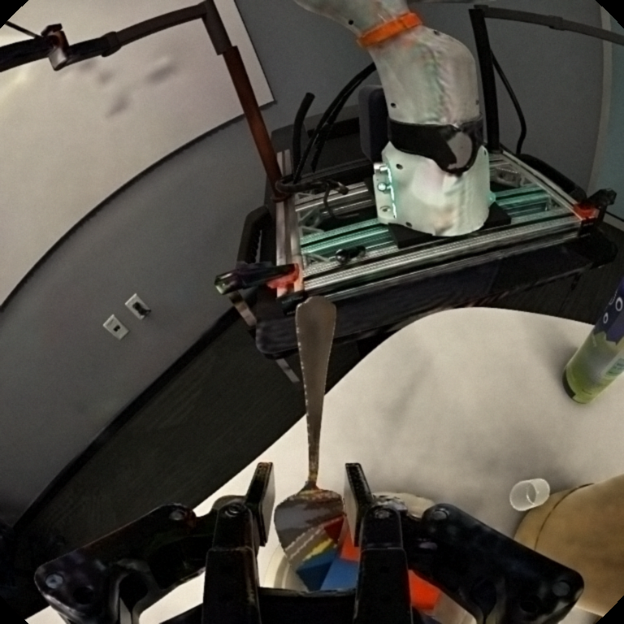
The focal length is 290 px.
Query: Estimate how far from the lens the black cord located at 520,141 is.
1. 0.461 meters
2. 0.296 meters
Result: 1. 0.461 meters
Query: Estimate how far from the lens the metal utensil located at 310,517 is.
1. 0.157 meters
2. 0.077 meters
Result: 1. 0.157 meters
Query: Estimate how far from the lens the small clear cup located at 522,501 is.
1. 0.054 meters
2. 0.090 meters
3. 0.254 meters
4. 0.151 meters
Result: 4. 0.151 meters
